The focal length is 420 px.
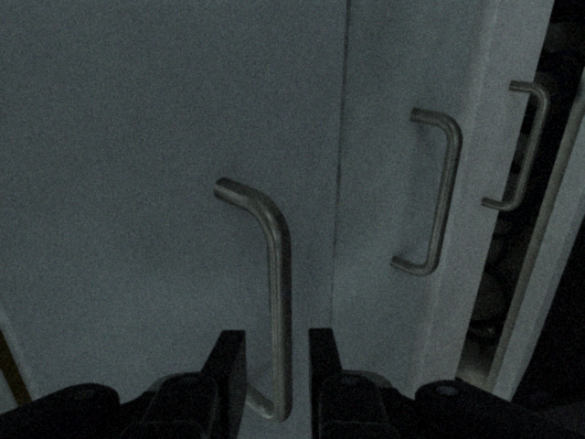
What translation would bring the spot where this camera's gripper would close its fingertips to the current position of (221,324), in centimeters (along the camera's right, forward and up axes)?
(-2.4, 3.6, 0.3)

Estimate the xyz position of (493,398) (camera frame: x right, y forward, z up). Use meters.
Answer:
(0.038, 0.078, -0.034)

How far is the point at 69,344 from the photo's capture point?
0.12m

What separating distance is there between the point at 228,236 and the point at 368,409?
0.09m

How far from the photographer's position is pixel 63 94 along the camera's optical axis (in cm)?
9.7

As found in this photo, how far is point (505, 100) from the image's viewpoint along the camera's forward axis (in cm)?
32.9

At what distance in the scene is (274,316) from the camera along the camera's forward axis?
144 millimetres

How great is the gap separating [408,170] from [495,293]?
43.1 centimetres

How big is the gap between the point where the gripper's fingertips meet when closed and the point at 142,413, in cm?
5.4

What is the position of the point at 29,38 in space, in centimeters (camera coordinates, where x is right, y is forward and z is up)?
(-5.6, 8.8, 3.8)

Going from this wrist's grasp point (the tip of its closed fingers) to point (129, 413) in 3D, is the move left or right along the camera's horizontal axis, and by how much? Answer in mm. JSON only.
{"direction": "left", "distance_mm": 28}

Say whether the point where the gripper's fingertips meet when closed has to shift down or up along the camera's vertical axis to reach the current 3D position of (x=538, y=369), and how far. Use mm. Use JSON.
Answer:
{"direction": "down", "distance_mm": 225}

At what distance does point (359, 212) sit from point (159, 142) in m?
0.13

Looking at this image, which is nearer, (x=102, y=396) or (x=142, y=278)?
(x=102, y=396)

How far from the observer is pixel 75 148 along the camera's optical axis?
0.10 m

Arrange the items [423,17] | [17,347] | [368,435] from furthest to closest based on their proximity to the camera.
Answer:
[423,17], [17,347], [368,435]

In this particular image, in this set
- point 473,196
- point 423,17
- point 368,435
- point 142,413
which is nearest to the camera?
point 368,435

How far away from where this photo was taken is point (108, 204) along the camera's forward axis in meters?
0.11

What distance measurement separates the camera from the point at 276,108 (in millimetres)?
152

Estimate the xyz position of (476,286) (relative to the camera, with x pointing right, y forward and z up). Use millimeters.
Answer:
(211, 475, -77)

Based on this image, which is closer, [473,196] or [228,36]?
[228,36]

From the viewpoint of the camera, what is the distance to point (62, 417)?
0.07 metres

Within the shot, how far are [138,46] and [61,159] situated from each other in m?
0.04

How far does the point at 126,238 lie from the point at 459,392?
95 millimetres

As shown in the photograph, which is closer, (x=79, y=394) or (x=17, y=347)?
(x=79, y=394)

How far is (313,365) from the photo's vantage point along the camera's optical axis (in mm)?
102

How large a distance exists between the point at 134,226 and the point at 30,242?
2.8 cm
